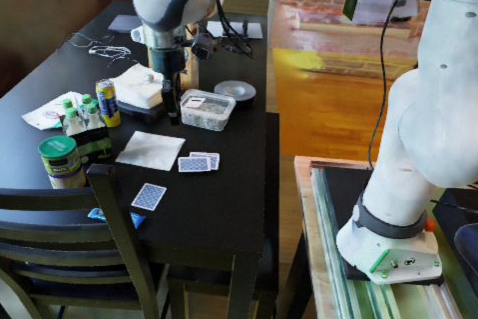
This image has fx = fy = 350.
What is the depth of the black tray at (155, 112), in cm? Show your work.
Real size ≈ 13.6 cm
Edges: (121, 111), (161, 113)
Apparent size = √((161 − 121)² + (113 − 111)²) = 40 px
Depth = focal length × real size ÷ apparent size = 350 × 13.6 ÷ 40 = 119.0 cm
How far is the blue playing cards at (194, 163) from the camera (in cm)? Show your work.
Real size ≈ 8.7 cm
Edges: (178, 165), (208, 163)
Apparent size = √((208 − 178)² + (165 − 163)²) = 30 px
Depth = focal length × real size ÷ apparent size = 350 × 8.7 ÷ 30 = 101.5 cm
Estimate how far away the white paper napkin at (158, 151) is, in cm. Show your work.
Real size ≈ 16.4 cm
Edges: (125, 146), (177, 155)
Apparent size = √((177 − 125)² + (155 − 146)²) = 53 px
Depth = focal length × real size ÷ apparent size = 350 × 16.4 ÷ 53 = 108.3 cm
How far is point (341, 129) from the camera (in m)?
2.581
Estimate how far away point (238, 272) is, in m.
0.890
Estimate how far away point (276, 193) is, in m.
1.405
